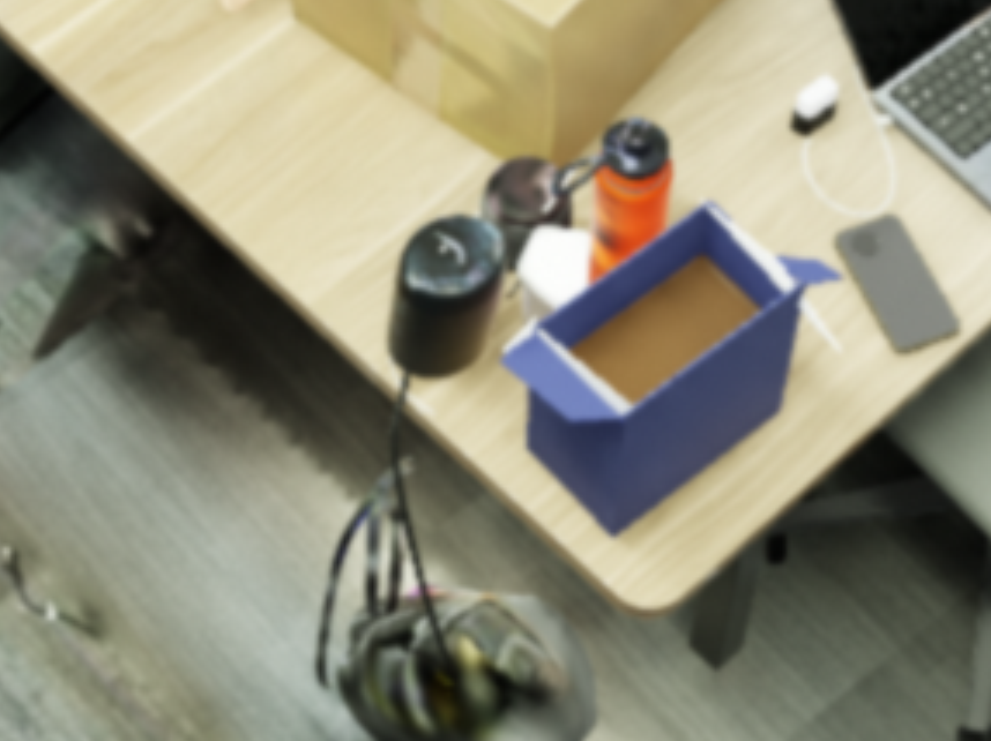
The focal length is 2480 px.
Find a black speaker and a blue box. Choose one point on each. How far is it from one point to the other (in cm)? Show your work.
Black speaker: pixel (459, 261), depth: about 235.7 cm
Blue box: pixel (687, 375), depth: about 222.5 cm
Difference in the image plane: about 23.6 cm
Depth difference = 235.7 - 222.5 = 13.2 cm
Total distance = sqrt(difference in the image plane^2 + depth difference^2) = sqrt(23.6^2 + 13.2^2) = 27.0 cm
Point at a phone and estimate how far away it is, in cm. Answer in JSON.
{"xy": [895, 254], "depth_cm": 254.3}
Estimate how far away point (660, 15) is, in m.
2.56
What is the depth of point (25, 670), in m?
3.10
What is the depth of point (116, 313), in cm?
333.3
